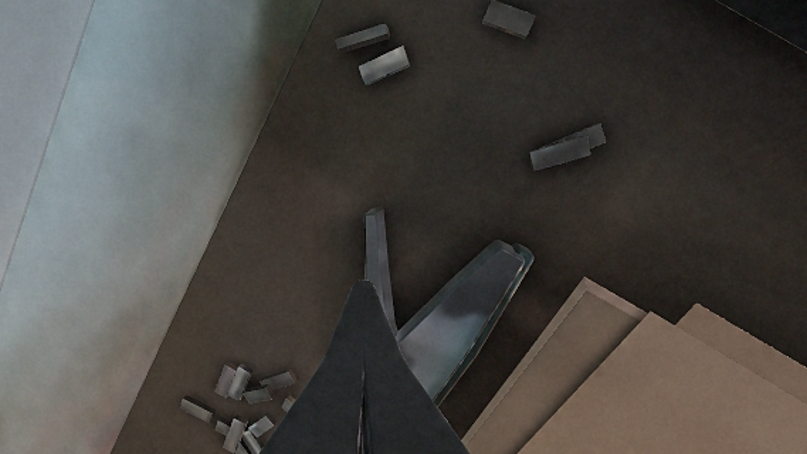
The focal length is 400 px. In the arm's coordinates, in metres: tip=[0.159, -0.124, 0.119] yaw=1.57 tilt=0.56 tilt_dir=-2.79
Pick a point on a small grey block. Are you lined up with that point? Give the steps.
Small grey block: at (512, 19)
Where the gripper would land: (407, 220)
Offset right in the image ~ 0.046 m
Offset up in the image ~ 0.096 m
Image right, in the arm's axes = (cos(yaw), sin(yaw)) = (cos(1.57), sin(1.57)) = (0.001, 1.000)
Image up, in the arm's axes = (-sin(yaw), cos(yaw)) = (-1.000, 0.001)
Move = offset right * image right + offset up * image up = 0.046 * (0.001, 1.000) + 0.096 * (-1.000, 0.001) = (-0.096, 0.046) m
Goal = tip + move = (0.159, -0.124) + (-0.096, 0.046) = (0.063, -0.078) m
Distance to move = sqrt((-0.096)**2 + 0.046**2) = 0.106 m
Lined up (within 0.02 m)? 0.106 >= 0.02, so no
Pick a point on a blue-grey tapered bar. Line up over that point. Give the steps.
Blue-grey tapered bar: at (438, 348)
Where the gripper would land: (407, 220)
Offset right in the image ~ 0.021 m
Offset up in the image ~ -0.066 m
Image right, in the arm's axes = (cos(yaw), sin(yaw)) = (cos(1.57), sin(1.57)) = (0.001, 1.000)
Image up, in the arm's axes = (-sin(yaw), cos(yaw)) = (-1.000, 0.001)
Move = offset right * image right + offset up * image up = 0.021 * (0.001, 1.000) + (-0.066) * (-1.000, 0.001) = (0.066, 0.021) m
Goal = tip + move = (0.159, -0.124) + (0.066, 0.021) = (0.225, -0.103) m
Distance to move = sqrt(0.066**2 + 0.021**2) = 0.069 m
Lined up to begin with (within 0.02 m)? 0.069 >= 0.02, so no
